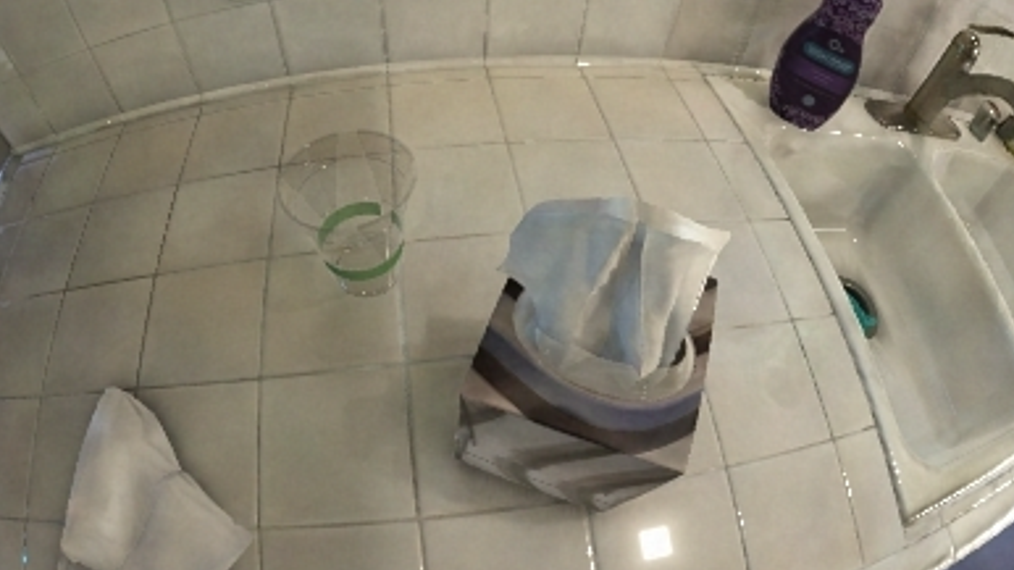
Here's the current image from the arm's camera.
Which is the more faraway one, the striped tissue box at pixel [608, 439] or the white napkin? Answer: The white napkin.
How do the clear plastic cup at pixel [340, 179] and the purple soap bottle compare, which is closer to the camera? Answer: The clear plastic cup.
The purple soap bottle at pixel [802, 74] and the white napkin at pixel [153, 550]: distance in inches? Answer: Roughly 30.7 inches.
Is the clear plastic cup at pixel [340, 179]'s width bigger than 7 inches? Return a boolean. Answer: False
